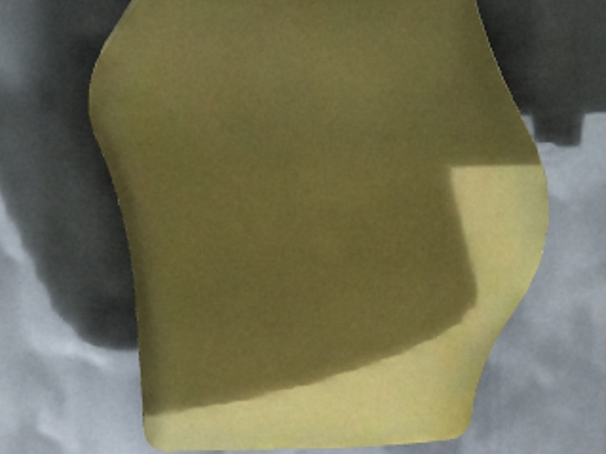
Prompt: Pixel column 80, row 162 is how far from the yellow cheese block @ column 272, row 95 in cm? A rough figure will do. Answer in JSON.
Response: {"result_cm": 4}

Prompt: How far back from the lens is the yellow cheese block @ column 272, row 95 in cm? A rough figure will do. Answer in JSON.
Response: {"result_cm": 12}

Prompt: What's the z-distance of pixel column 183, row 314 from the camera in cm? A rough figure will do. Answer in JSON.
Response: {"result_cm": 13}

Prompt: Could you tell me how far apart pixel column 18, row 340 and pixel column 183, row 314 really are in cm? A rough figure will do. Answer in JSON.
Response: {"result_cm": 4}

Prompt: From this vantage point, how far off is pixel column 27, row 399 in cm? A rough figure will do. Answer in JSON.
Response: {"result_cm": 16}

